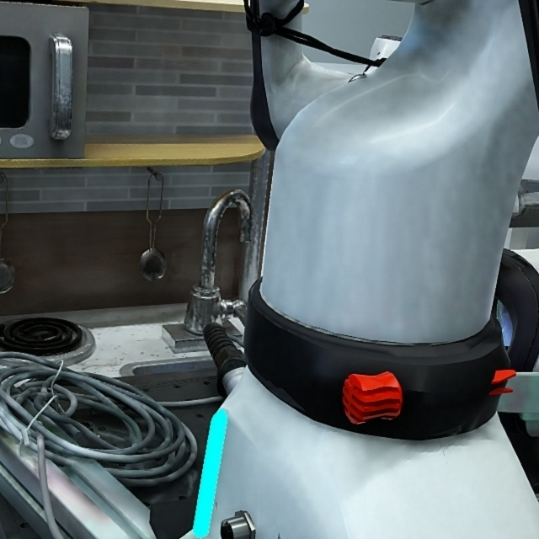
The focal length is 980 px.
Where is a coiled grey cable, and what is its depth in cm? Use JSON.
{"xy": [92, 380], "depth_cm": 68.6}
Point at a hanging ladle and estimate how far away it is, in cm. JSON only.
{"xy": [148, 262], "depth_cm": 126.6}
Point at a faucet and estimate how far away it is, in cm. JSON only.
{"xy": [238, 194], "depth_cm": 122.3}
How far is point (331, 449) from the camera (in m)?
0.418
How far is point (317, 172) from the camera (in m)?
0.410
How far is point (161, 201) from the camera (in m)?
1.250
